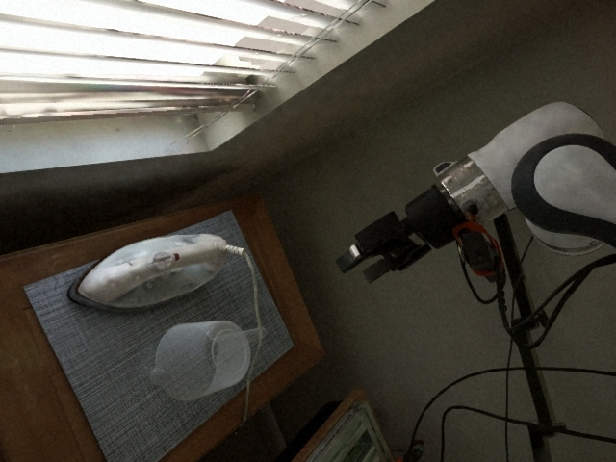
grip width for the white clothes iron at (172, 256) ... 11 cm.
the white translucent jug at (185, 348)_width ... 16 cm.
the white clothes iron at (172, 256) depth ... 70 cm.
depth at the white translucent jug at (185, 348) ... 73 cm.
